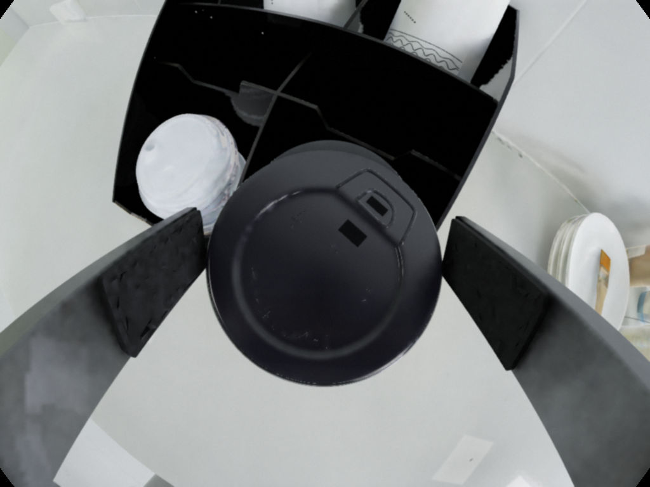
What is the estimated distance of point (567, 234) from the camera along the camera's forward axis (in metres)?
0.208

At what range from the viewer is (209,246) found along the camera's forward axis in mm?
85

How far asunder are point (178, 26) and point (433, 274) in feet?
0.863

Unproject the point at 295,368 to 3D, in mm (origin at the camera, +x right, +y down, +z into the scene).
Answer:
(-9, 40, 79)

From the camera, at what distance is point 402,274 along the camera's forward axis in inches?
3.30

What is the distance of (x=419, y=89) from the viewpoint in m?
0.150

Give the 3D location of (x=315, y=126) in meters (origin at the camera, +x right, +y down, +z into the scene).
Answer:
(-0.006, -0.080, 0.174)

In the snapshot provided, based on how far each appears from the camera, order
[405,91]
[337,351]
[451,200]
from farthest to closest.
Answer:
[405,91]
[451,200]
[337,351]

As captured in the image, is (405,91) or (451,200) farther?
(405,91)

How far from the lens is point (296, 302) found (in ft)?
0.274

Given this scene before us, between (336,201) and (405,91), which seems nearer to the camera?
(336,201)

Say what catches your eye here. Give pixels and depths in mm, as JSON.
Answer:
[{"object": "wooden brush", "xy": [602, 274], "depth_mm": 196}, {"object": "stacked white lid", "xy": [200, 163], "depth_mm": 175}]

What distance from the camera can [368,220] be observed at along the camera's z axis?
0.087m

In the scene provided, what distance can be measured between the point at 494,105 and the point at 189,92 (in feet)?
0.791

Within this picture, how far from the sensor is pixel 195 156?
0.176 m

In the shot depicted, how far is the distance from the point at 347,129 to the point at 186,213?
0.648 ft

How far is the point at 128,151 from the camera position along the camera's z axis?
0.190 metres
